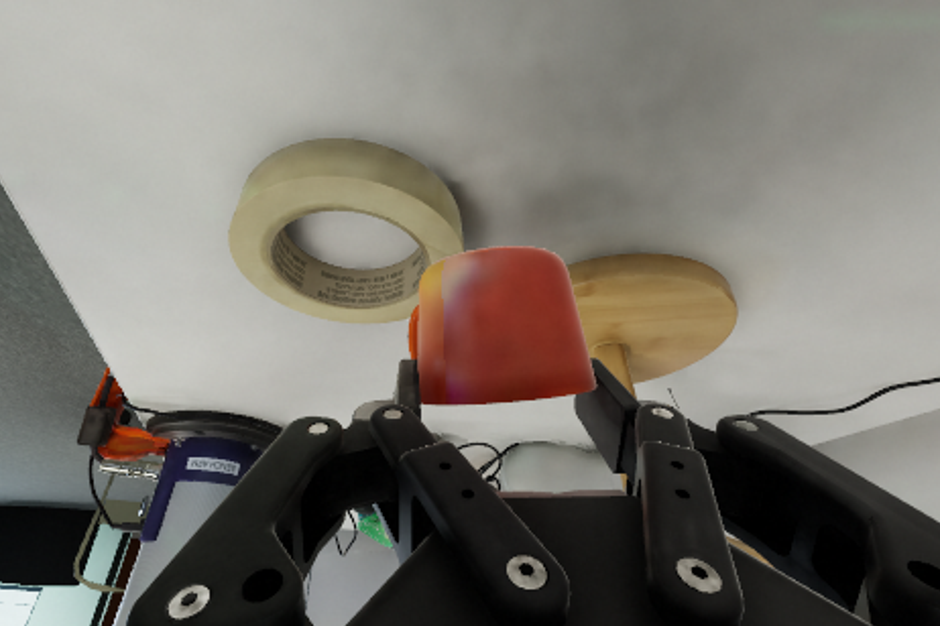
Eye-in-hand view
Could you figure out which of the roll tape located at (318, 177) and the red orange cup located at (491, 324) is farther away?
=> Probably the roll tape.
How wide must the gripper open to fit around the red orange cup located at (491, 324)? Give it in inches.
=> Approximately 1.8 inches.
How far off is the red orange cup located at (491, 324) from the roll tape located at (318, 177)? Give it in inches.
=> My estimate is 3.8 inches.
